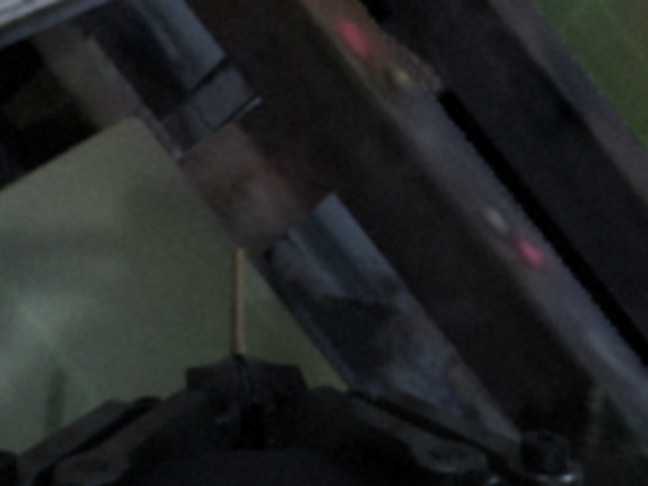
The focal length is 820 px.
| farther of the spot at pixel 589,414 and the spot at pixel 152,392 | The spot at pixel 589,414. |
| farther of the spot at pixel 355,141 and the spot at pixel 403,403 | The spot at pixel 355,141. |
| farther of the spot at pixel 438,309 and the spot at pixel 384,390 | The spot at pixel 384,390. |
